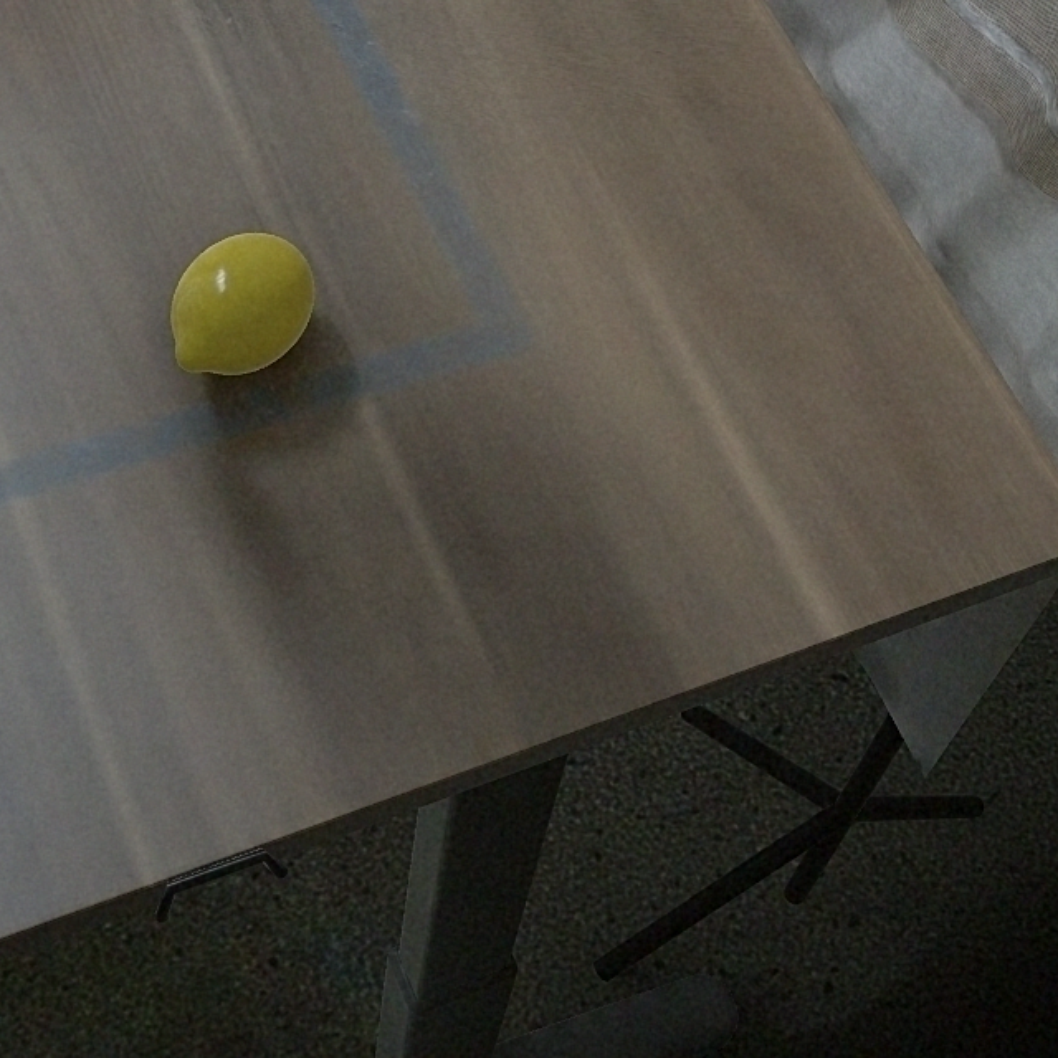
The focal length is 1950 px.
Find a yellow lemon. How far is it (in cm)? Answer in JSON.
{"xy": [212, 301], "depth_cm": 93.0}
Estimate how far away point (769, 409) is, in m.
1.026
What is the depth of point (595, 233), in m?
1.066
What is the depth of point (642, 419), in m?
1.009
